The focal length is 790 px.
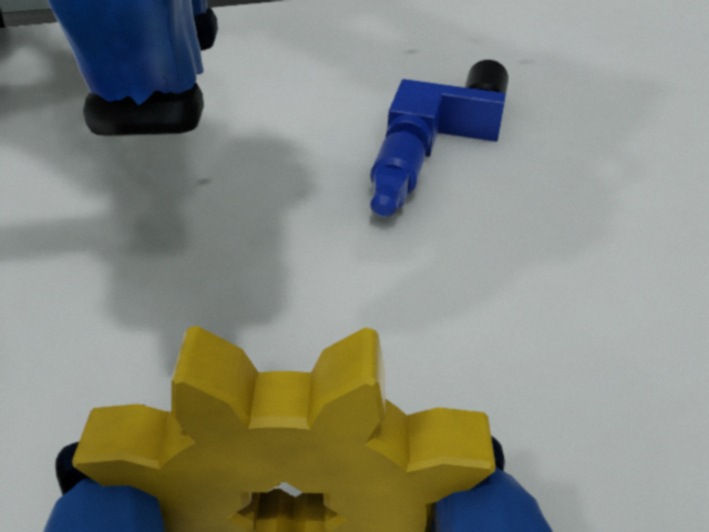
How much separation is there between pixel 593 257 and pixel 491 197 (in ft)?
0.132

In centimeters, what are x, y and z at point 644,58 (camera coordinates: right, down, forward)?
(12.9, -9.3, 35.2)

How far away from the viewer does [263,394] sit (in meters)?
0.105

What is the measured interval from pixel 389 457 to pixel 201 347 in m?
0.029

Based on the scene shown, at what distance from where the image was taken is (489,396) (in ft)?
0.626

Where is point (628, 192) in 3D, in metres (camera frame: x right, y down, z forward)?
(0.092, -0.025, 0.265)

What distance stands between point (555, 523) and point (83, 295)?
13.3 centimetres

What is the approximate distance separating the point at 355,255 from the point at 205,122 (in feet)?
0.309

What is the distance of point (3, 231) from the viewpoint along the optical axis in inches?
9.21

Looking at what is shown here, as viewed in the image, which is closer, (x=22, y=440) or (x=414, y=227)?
(x=22, y=440)

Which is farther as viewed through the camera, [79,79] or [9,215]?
[79,79]

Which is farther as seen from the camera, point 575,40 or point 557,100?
point 575,40

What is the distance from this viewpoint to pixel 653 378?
0.198 metres

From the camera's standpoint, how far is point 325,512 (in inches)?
4.74

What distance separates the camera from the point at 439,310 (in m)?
0.214

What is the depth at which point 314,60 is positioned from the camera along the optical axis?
336 millimetres

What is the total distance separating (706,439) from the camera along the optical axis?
183 mm

